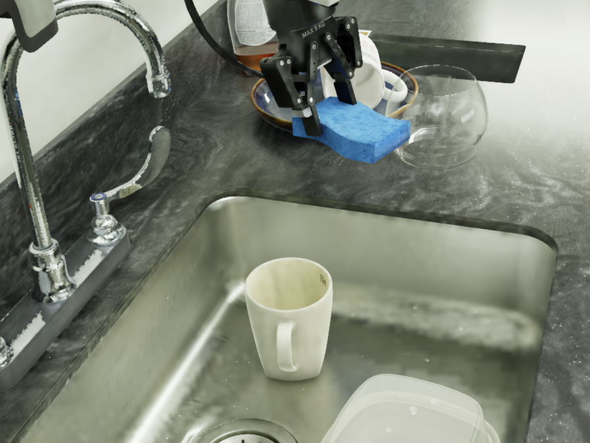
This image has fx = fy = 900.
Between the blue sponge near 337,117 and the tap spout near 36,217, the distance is 36.2 centimetres.
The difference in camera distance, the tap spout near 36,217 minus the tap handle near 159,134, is -13.9 centimetres.
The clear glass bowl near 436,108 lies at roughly 101.4 centimetres from the camera.
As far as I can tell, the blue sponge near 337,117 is 101.5 centimetres from the camera.
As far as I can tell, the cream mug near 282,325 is 91.2 centimetres from the camera.
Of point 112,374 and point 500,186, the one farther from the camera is point 500,186.
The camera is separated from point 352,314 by 107.4 centimetres.
